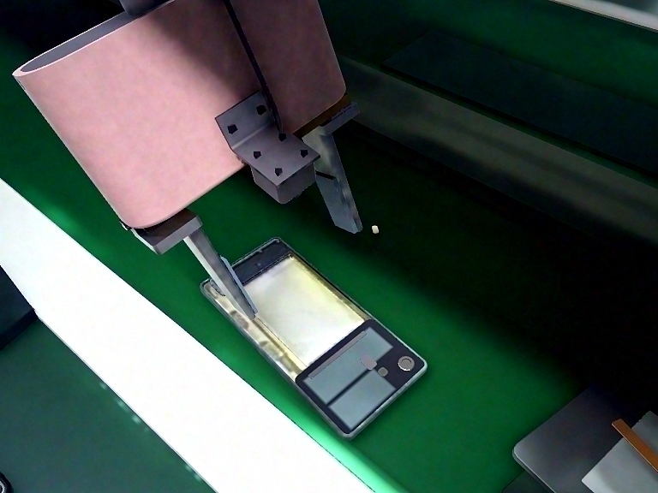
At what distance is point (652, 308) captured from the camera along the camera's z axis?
1.337 feet

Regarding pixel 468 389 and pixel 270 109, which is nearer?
pixel 270 109

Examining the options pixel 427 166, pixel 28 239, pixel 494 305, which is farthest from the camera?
pixel 427 166

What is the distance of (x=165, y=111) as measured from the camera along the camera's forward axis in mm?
247

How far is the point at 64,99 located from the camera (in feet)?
0.736

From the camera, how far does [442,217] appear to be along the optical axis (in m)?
0.474

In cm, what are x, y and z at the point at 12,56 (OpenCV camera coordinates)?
(-38.5, -23.2, 67.0)

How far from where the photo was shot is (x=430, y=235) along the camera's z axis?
0.460m

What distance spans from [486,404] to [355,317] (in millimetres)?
104

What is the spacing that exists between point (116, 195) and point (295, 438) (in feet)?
0.570

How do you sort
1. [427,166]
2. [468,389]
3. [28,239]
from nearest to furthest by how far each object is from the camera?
[468,389]
[28,239]
[427,166]

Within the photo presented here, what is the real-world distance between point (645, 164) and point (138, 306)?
1.473 feet

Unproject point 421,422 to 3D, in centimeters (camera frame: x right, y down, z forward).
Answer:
(5.9, 11.2, 35.0)

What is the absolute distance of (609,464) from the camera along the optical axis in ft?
1.056

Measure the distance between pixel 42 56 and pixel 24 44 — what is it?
538 millimetres

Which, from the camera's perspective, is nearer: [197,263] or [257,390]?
[257,390]

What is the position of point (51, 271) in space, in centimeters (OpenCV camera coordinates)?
(-20.9, 1.9, 41.6)

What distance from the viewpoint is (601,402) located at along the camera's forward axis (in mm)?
348

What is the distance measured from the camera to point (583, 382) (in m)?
0.368

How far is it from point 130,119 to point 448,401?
0.257 metres

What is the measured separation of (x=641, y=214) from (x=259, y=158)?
1.129 ft

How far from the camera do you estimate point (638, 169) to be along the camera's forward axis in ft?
1.628

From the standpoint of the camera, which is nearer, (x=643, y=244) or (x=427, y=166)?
(x=643, y=244)
